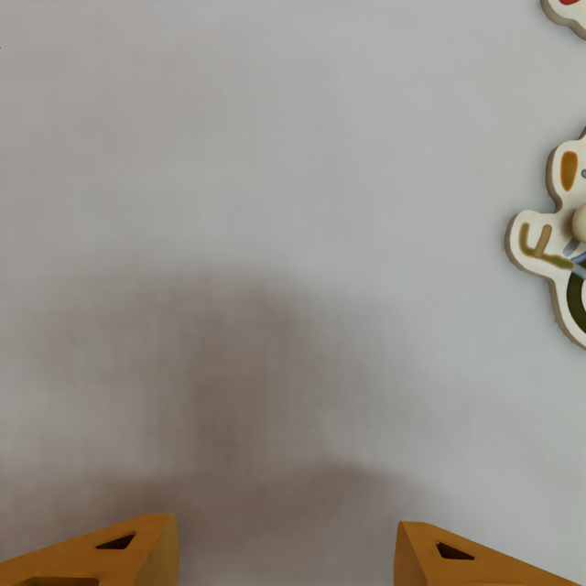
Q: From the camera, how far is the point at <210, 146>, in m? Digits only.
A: 0.138
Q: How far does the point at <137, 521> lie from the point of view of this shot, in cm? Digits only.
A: 8.1
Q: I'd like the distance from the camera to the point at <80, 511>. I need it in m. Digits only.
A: 0.132
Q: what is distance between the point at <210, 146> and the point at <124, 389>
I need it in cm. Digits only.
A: 6.9
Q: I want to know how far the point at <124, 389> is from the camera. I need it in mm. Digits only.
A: 134
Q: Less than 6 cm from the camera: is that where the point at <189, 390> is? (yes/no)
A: no
